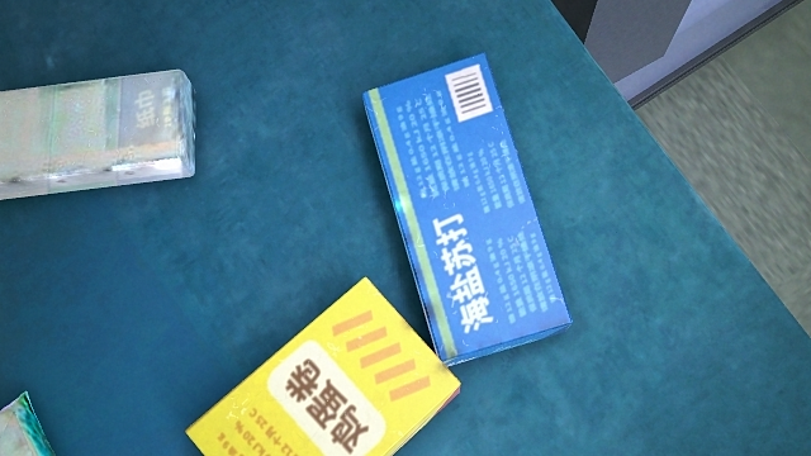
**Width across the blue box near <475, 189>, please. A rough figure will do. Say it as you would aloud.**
ten centimetres

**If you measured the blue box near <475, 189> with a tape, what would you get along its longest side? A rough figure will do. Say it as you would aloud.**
twenty-two centimetres

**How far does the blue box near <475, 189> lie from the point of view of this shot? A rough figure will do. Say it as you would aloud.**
seventy-three centimetres

